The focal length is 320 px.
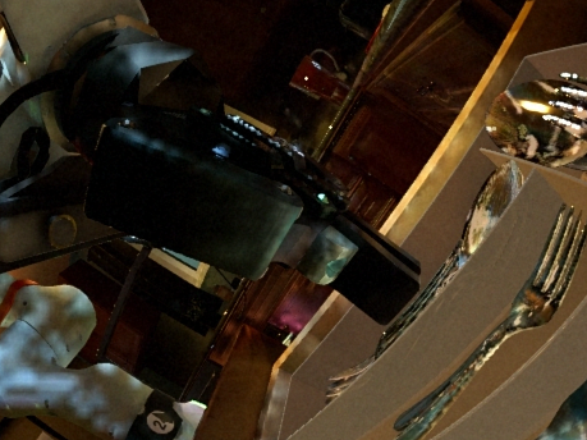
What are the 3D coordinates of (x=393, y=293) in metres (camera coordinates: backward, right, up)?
(-0.100, 0.033, -0.024)

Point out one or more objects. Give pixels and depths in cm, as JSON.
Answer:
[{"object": "small fork", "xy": [537, 303], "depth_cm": 11.6}]

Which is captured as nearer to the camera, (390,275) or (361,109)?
(390,275)

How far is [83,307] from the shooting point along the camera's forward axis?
405mm

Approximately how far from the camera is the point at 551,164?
0.12 meters

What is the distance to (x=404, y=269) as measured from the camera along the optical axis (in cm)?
10.0

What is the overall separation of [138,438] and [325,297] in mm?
1180

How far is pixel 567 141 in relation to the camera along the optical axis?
0.12 meters

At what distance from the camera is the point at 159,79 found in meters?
0.11

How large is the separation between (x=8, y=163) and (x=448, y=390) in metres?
0.30

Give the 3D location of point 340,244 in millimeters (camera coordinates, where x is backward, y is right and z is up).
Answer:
(-94, 14, -7)

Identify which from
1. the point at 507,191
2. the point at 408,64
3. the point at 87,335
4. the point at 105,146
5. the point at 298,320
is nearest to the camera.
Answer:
the point at 105,146

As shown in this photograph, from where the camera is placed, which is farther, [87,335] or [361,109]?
[361,109]

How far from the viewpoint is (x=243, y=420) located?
0.22 m

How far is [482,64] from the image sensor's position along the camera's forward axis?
0.941 feet

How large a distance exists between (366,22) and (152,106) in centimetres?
111.9

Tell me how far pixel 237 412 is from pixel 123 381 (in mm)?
224

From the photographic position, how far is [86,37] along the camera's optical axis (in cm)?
11.7
